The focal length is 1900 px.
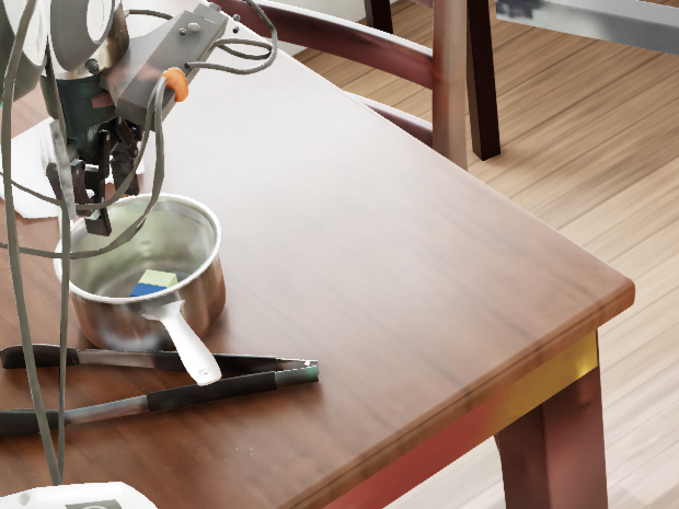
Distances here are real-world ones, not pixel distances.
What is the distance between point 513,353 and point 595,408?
0.636 feet

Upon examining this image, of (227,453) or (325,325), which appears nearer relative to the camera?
(227,453)

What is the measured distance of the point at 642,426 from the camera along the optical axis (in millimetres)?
2617

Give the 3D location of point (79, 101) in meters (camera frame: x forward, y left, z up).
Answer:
(1.586, 0.217, 0.128)

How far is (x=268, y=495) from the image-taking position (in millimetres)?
1576

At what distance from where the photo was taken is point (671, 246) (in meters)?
2.897

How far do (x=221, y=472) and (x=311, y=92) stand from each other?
0.552 meters

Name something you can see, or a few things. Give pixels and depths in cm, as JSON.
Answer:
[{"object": "block", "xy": [157, 276], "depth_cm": 176.2}]

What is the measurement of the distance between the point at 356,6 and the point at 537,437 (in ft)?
5.871

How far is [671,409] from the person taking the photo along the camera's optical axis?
263.3 cm

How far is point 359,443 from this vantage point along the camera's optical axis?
5.275 ft

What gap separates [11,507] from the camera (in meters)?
0.981

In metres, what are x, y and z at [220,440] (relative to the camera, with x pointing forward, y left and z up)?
(1.633, 0.102, -0.160)

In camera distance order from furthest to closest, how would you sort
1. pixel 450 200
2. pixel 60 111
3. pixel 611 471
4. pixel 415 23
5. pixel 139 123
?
1. pixel 415 23
2. pixel 611 471
3. pixel 450 200
4. pixel 139 123
5. pixel 60 111

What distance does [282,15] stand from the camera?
2237 mm

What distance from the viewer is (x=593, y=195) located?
301.8cm

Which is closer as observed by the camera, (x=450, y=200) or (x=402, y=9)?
(x=450, y=200)

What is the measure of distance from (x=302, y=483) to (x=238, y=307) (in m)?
0.241
